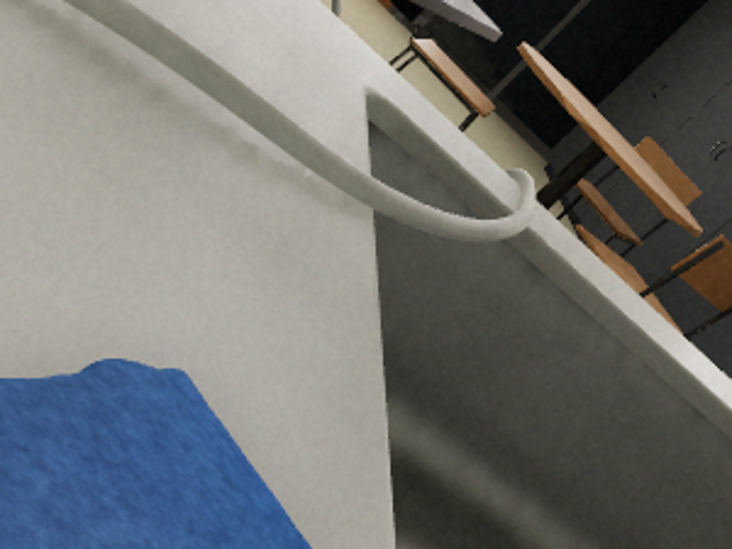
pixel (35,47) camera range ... 8.4 in
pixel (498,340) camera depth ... 20.4 in
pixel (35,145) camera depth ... 7.2 in
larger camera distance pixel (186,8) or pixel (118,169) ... pixel (186,8)
